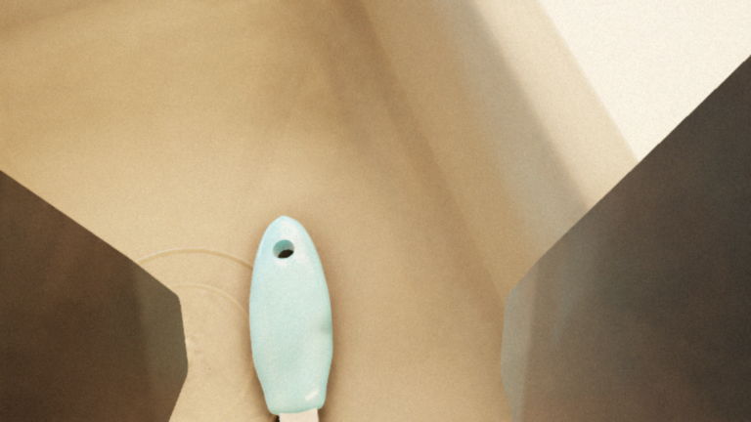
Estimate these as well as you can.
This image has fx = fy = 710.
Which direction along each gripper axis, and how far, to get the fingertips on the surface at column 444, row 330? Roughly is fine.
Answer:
2cm to the right, then 5cm down, then 7cm forward
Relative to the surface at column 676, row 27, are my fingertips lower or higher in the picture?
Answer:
lower
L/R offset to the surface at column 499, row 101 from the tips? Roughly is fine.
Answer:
3cm to the right
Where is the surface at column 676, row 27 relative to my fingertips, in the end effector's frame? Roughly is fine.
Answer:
6cm to the right, then 3cm up, then 6cm forward
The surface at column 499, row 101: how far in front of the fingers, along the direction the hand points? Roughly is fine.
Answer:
5cm
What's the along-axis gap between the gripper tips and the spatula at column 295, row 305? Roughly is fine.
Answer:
7cm
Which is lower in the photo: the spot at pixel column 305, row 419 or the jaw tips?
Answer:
the spot at pixel column 305, row 419
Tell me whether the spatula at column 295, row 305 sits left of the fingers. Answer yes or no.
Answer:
yes
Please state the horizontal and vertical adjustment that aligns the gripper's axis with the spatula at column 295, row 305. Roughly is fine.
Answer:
2cm to the left, then 4cm down
